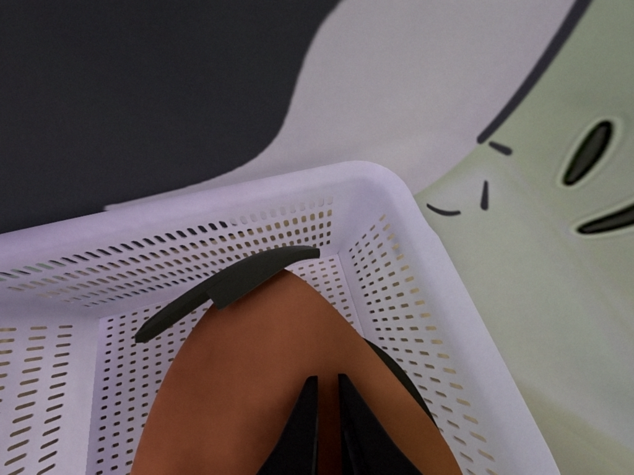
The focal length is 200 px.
How far are the white plastic basket at (478, 362) and the point at (519, 453) from each other?
It's about 0.039 meters.

Now determine: the white plastic basket at (478, 362) or the point at (243, 314), which is farther from the camera?
The white plastic basket at (478, 362).

How big is the depth gap between the point at (65, 312) and the point at (519, 453)?
The point at (65, 312) is 0.091 meters farther back.

The point at (29, 443) — depth?
Roughly 0.148 meters.

